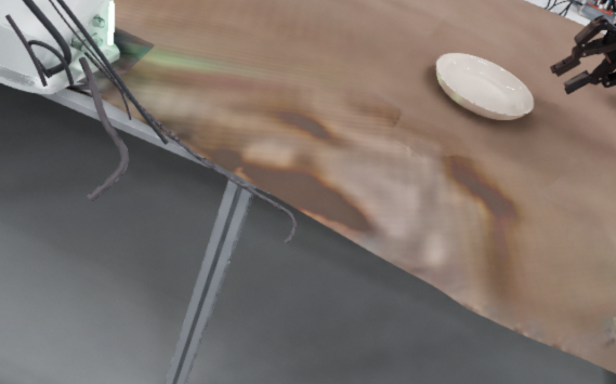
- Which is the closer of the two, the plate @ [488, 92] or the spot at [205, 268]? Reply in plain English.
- the spot at [205, 268]
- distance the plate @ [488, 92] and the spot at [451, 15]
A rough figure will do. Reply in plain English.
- Roughly 13 inches.
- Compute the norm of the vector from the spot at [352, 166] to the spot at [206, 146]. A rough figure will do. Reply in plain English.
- That's roughly 8 inches.
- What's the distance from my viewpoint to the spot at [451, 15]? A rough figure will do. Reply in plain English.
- The camera is 58 inches from the spot at [451, 15].
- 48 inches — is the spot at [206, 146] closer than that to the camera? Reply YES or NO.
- YES
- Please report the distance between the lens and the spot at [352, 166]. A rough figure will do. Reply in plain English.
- Maybe 37 inches.
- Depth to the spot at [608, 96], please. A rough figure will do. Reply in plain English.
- 55 inches from the camera.
